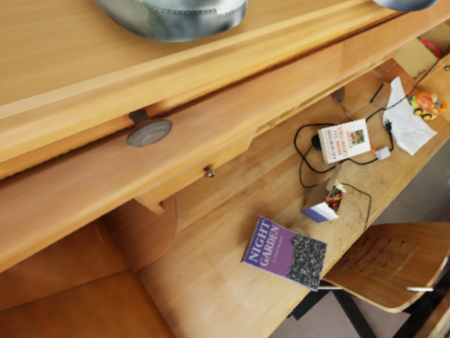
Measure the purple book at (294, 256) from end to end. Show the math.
True span: about 17.4 cm
Edges: (248, 238), (322, 267)
Apparent span = sqrt((322 - 248)^2 + (267 - 238)^2) = 79 px
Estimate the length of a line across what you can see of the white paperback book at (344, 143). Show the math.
True span: about 10.3 cm
Edges: (340, 124), (348, 156)
Apparent span = sqrt((348 - 340)^2 + (156 - 124)^2) = 33 px
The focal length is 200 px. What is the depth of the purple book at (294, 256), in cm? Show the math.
Depth = focal length * true span / apparent span = 200 * 17.4 / 79 = 44.1 cm
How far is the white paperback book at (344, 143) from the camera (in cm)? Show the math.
Depth = focal length * true span / apparent span = 200 * 10.3 / 33 = 62.4 cm
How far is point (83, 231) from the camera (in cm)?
32.6
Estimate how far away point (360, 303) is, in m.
1.237
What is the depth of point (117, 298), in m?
0.296
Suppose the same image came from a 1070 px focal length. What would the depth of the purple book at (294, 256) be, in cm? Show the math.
Depth = focal length * true span / apparent span = 1070 * 17.4 / 79 = 235.7 cm
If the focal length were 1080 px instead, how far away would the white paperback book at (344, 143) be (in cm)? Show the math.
Depth = focal length * true span / apparent span = 1080 * 10.3 / 33 = 337.1 cm
